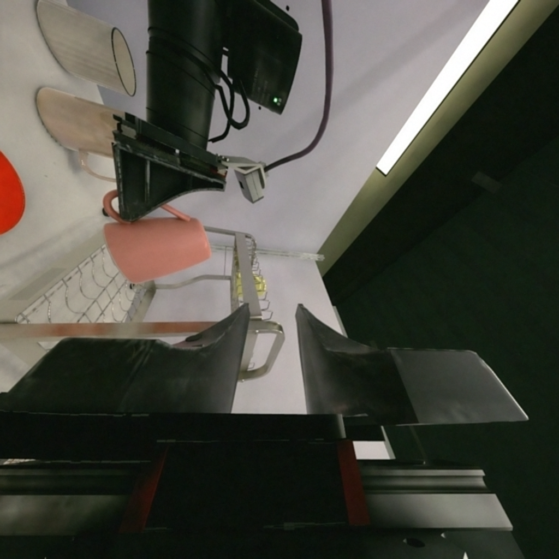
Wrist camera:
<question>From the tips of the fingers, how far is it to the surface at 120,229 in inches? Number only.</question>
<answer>8.0</answer>
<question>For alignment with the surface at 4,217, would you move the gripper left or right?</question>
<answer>left</answer>
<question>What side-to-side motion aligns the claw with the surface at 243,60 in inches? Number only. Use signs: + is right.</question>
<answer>-1.1</answer>
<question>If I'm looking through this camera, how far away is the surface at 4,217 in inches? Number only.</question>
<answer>7.9</answer>
